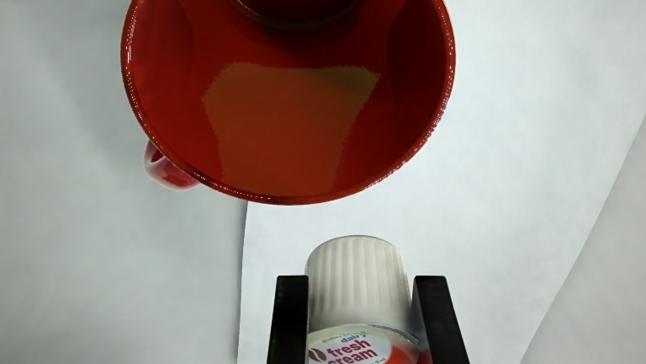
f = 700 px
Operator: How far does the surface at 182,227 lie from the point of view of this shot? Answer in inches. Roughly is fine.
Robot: 15 inches.
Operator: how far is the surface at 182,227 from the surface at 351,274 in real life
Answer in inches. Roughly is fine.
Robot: 9 inches.
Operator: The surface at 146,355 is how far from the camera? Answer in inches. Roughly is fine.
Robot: 17 inches.
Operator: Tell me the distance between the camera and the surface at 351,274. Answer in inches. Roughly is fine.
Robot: 6 inches.
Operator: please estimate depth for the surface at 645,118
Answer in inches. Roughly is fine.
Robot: 13 inches.
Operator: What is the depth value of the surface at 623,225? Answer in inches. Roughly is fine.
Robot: 15 inches.
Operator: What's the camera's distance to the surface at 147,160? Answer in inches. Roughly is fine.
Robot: 10 inches.
